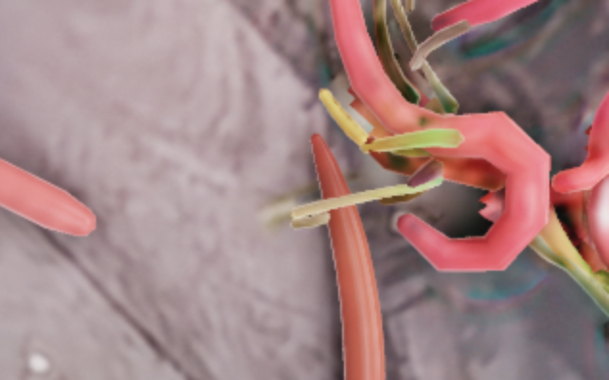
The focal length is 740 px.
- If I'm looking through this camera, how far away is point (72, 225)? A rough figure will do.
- Measured from the camera, point (72, 225) is 0.14 m away.
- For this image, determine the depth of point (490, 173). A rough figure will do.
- The image puts point (490, 173) at a depth of 0.14 m.
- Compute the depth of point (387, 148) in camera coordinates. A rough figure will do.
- Relative to the camera, point (387, 148) sits at a depth of 0.15 m.
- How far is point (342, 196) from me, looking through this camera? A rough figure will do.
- The camera's distance to point (342, 196) comes out to 0.14 m.
